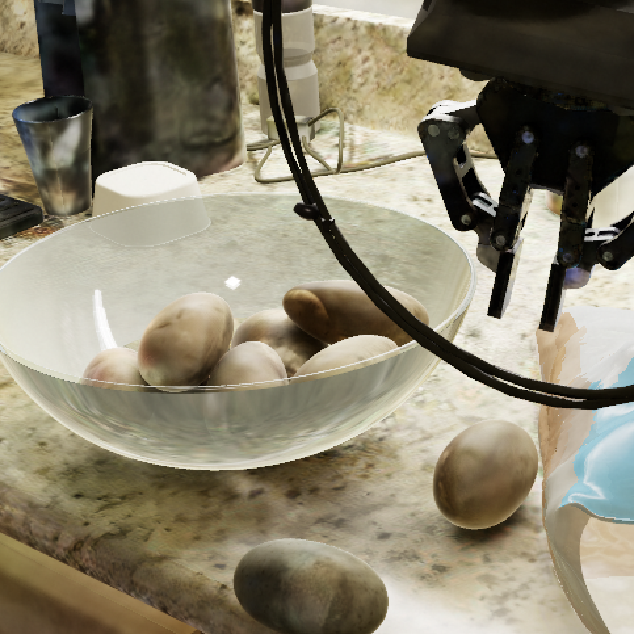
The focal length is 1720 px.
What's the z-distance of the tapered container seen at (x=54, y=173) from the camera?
The camera is 1.39 m from the tapered container seen at (x=54, y=173).
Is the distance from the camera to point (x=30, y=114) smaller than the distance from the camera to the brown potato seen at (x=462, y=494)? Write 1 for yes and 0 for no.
0
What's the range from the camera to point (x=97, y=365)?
Roughly 1.01 m.
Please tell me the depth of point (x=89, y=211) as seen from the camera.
Estimated at 1.42 m.
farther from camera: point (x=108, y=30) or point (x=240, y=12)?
It's point (x=240, y=12).
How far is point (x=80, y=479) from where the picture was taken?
1.01 m from the camera.
